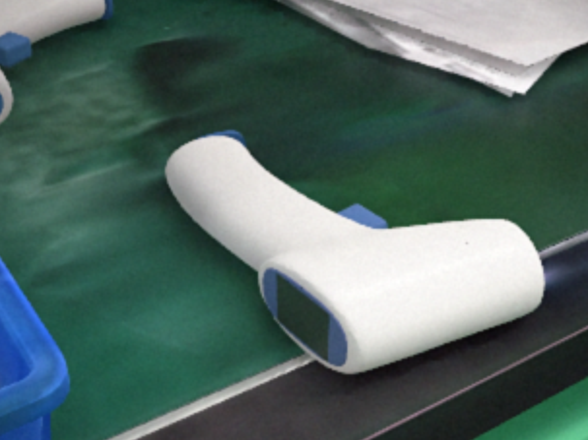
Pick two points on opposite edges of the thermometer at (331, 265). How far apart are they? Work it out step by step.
True span ≈ 12.2 cm
Edges: (194, 220), (504, 323)
Span in the image = sqrt((504 - 194)^2 + (323 - 220)^2) = 327 px
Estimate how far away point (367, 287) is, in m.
0.275
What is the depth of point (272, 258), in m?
0.293
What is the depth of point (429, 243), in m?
0.293
